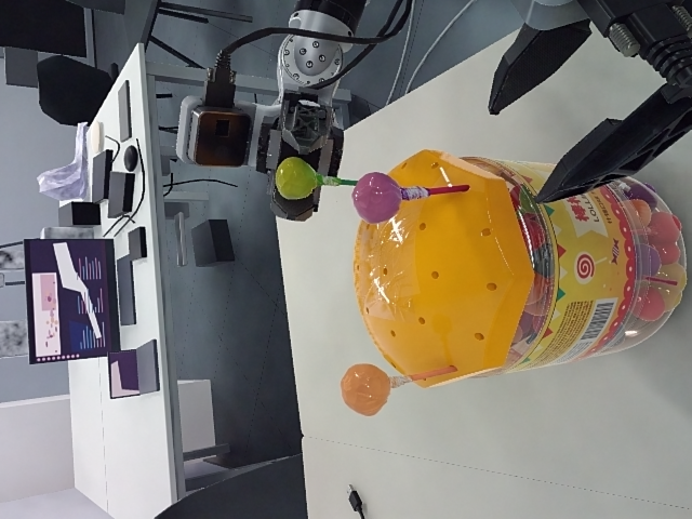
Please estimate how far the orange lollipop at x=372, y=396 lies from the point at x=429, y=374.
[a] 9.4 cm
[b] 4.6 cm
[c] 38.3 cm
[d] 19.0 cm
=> b
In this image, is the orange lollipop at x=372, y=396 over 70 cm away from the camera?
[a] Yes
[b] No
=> b
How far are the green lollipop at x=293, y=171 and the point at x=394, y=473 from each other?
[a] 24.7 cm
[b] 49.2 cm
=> b
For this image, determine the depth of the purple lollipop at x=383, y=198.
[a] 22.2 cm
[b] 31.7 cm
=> b
